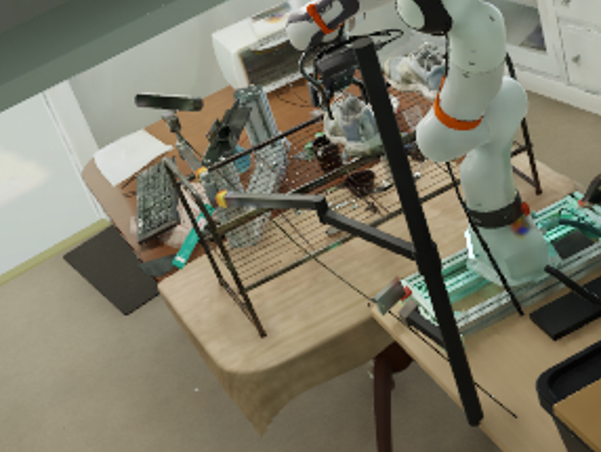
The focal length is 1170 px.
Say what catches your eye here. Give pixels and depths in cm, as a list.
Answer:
- shoe rack (251, 310): 274.1 cm

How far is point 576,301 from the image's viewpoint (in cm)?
237.9

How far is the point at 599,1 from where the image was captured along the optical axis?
4.351m

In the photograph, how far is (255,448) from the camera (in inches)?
142.81

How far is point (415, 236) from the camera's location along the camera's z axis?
197.6 cm

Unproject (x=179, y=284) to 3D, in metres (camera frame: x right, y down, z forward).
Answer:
(-0.315, 0.155, 3.093)

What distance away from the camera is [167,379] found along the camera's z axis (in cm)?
406.2

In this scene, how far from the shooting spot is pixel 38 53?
83.7 centimetres

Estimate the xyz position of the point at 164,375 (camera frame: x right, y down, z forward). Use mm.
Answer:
(-468, 518, 4086)

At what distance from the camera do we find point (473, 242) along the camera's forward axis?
2516 millimetres

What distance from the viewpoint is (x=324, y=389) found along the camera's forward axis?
3.765 meters
